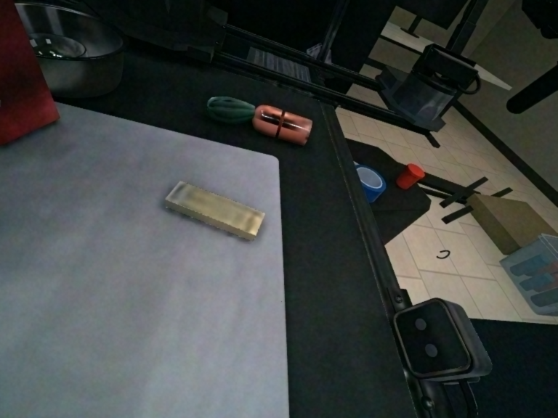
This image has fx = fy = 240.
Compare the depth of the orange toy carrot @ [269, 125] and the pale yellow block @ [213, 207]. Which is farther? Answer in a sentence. The orange toy carrot lies farther out.
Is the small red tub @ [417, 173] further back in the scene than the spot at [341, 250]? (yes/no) Yes.
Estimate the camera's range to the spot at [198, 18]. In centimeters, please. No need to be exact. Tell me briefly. Approximately 38 centimetres.
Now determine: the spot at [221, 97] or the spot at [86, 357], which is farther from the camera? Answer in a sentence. It would be the spot at [221, 97].
